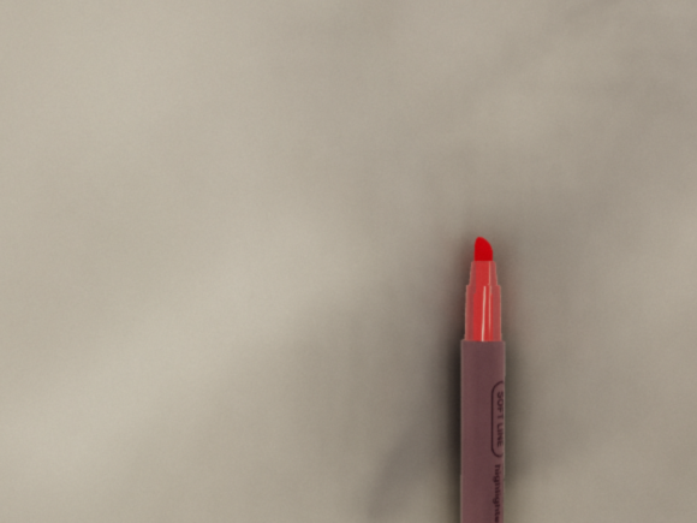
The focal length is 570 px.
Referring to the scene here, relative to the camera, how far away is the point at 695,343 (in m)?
0.158

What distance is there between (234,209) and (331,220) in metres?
0.027

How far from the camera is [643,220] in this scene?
161 mm

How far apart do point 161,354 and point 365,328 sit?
0.057 m

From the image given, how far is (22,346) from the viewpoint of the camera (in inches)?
6.25

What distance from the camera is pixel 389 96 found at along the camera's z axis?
0.537 feet

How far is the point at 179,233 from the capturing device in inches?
6.33

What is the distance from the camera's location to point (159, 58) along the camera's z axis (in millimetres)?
165

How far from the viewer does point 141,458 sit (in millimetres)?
156

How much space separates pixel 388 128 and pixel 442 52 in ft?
0.087

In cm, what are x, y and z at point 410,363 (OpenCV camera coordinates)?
(1.8, 2.9, 15.8)

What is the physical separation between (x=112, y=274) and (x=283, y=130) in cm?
6.2

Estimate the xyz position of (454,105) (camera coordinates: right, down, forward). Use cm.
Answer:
(3.0, -4.4, 16.4)

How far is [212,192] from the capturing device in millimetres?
162

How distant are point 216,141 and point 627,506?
0.155 metres

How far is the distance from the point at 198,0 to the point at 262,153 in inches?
1.80

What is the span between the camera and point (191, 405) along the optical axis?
157 millimetres

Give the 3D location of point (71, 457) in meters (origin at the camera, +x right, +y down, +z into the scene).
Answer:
(-0.075, 0.054, 0.156)
